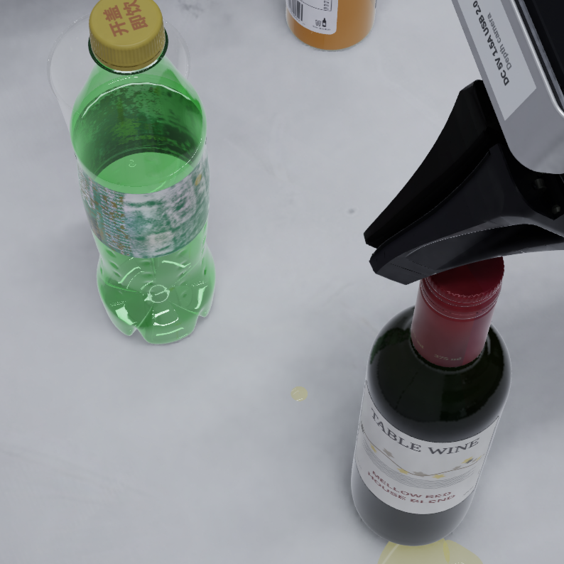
So is the wine bottle near (406, 411) further from the camera than 30 cm, would you say? Format: JSON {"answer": true}
Quick one: depth of the green plastic soda bottle near (141, 246) in centimetres? Roughly is fine. Format: JSON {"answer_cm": 73}
Report the depth value at point (542, 208). [centimetres] Roughly is fine. Format: JSON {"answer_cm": 51}
Is point (228, 351) more distant from the camera than 100 cm? Format: JSON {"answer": false}
